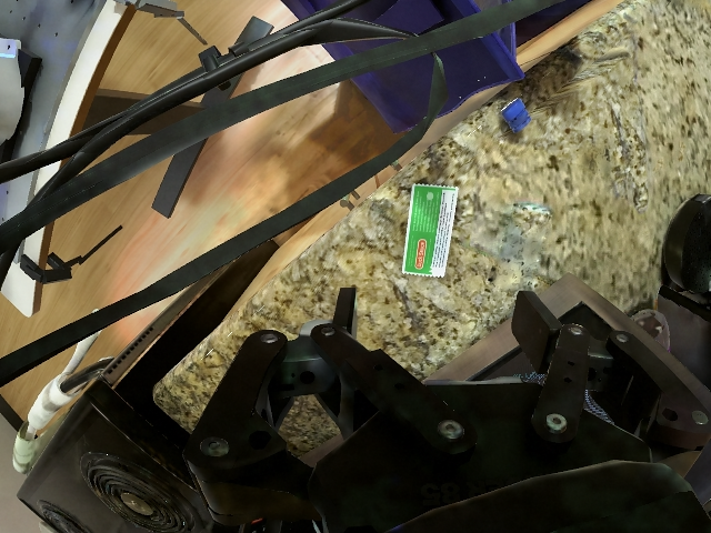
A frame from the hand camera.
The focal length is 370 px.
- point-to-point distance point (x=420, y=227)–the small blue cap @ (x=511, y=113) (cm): 14
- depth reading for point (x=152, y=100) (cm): 7
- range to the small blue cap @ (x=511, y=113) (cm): 29
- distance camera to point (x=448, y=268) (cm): 36
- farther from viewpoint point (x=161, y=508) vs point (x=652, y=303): point (x=161, y=508)
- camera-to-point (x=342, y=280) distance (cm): 37
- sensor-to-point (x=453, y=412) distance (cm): 8
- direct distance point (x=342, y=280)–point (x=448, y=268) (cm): 11
